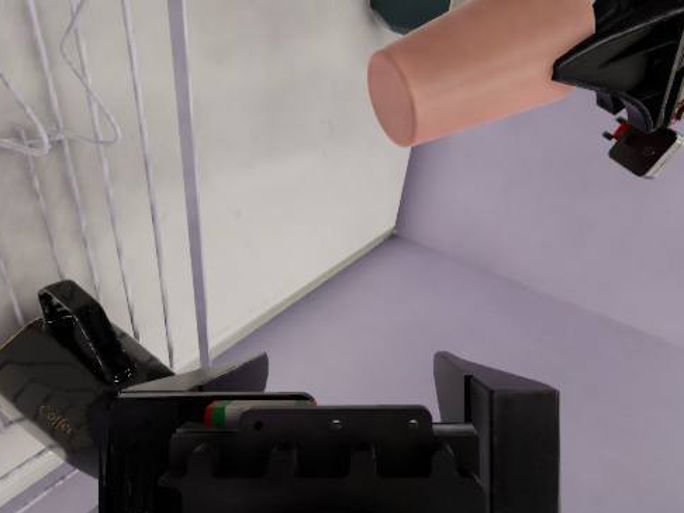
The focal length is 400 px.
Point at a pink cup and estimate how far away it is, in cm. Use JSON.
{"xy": [414, 90], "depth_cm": 23.2}
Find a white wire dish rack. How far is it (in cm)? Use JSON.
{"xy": [21, 141], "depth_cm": 22.5}
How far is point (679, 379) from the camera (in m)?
0.660
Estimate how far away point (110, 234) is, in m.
0.321
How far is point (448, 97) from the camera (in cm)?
24.0
